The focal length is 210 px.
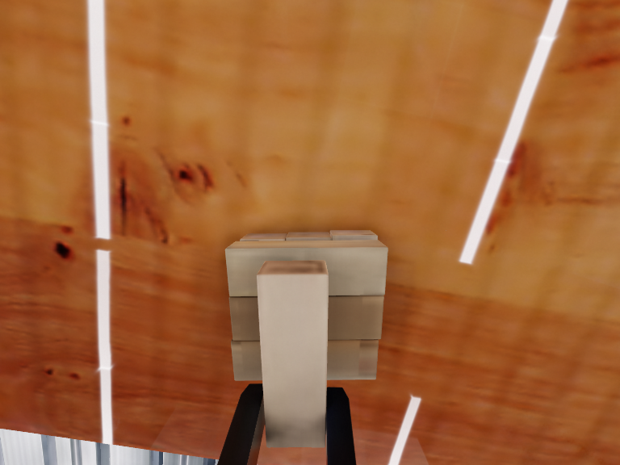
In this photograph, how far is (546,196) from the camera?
122mm

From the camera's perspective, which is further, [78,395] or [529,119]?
[78,395]

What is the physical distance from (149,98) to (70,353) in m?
0.172

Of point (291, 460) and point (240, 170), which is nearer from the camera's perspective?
point (240, 170)

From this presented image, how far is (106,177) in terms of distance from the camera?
0.119 meters

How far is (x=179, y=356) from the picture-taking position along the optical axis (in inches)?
5.66

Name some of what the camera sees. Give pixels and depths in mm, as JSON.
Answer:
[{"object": "long block", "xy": [295, 389], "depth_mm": 80}]

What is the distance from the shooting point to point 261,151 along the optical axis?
0.383 ft

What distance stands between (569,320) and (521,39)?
0.169 metres

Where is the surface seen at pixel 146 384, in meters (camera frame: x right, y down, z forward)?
(-0.114, 0.106, 0.148)

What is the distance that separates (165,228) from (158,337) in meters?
0.075

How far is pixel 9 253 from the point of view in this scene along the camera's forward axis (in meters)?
0.129

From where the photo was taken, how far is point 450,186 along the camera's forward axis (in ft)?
0.397

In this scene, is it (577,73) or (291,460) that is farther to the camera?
(291,460)

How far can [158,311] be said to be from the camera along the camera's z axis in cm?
13.7

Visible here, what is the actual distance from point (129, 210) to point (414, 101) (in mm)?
169

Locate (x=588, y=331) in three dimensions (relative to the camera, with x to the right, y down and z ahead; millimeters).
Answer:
(183, 65, 140)

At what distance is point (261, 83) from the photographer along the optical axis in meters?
0.110
